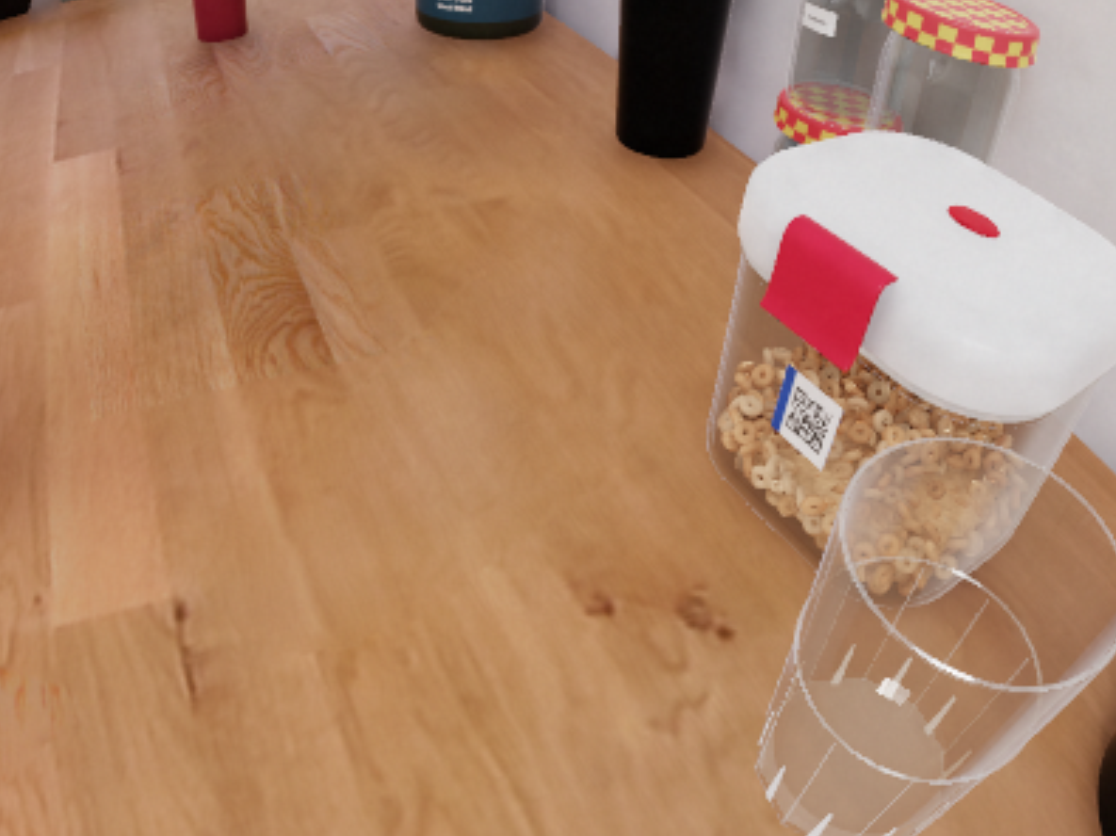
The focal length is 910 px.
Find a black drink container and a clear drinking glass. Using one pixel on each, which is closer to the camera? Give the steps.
Black drink container: at (659, 88), depth: about 61.6 cm
Clear drinking glass: at (874, 727), depth: about 21.1 cm
Compare the depths: 21.1 < 61.6
Closer to the camera: clear drinking glass
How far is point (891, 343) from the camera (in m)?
0.280
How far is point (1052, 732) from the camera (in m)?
0.295
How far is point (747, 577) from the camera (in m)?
0.361
